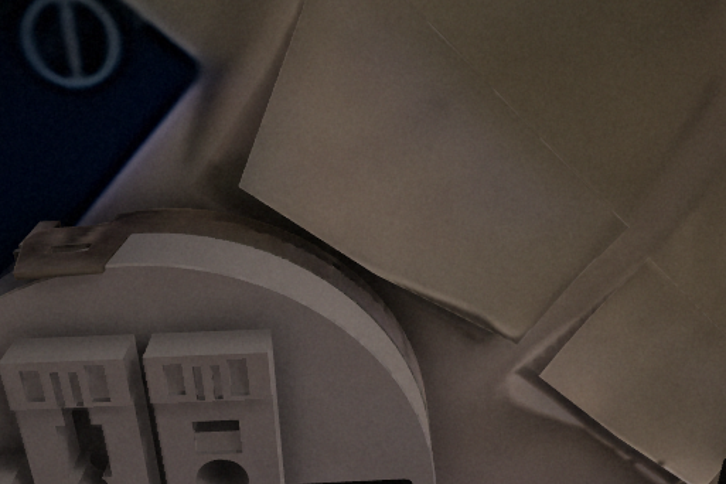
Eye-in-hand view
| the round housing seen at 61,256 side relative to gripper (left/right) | left |
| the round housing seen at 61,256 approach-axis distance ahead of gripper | 5.8 cm |
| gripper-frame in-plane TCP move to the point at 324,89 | 0.5 cm left, 2.3 cm up |
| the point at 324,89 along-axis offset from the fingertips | 8.2 cm |
